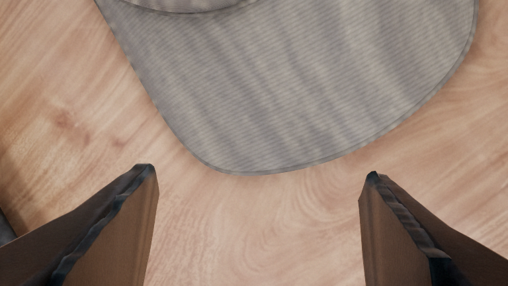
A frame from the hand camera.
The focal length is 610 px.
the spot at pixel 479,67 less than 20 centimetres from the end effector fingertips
Yep.
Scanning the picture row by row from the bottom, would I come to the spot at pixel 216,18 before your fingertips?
Nope.
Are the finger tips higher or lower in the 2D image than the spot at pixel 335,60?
The finger tips are lower in the 2D image.
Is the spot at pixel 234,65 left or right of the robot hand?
From what I can see, left.
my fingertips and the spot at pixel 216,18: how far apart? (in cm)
It's 13.6 centimetres.
